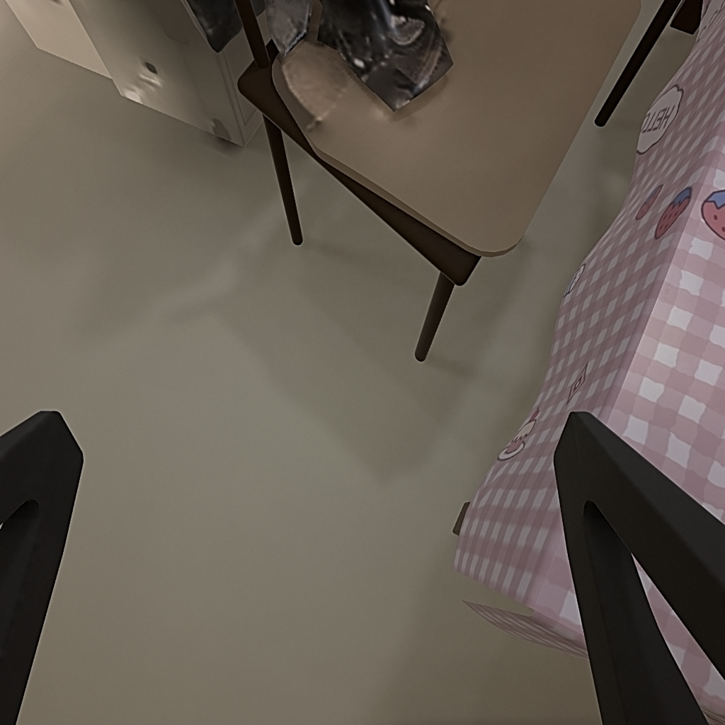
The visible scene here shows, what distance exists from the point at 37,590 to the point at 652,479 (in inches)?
3.82

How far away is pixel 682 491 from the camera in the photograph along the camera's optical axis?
0.07m

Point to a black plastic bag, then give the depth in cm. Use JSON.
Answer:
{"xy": [405, 66], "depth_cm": 66.2}

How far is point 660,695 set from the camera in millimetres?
79

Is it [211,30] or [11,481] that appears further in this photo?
[211,30]

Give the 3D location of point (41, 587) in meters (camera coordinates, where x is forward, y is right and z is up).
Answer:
(0.091, -0.054, -0.037)

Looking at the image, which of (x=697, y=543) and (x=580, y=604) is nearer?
(x=697, y=543)

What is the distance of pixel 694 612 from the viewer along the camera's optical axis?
0.06m

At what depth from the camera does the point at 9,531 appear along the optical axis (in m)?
0.09

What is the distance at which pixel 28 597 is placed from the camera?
0.09 metres

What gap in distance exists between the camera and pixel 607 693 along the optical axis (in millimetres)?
84

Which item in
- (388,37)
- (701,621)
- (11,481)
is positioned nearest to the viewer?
(701,621)

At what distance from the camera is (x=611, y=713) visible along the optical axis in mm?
83

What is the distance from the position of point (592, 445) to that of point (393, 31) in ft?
2.35

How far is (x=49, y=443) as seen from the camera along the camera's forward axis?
93 millimetres

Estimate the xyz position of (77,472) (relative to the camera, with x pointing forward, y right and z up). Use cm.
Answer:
(10.2, -5.3, -2.1)

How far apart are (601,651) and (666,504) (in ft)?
0.10
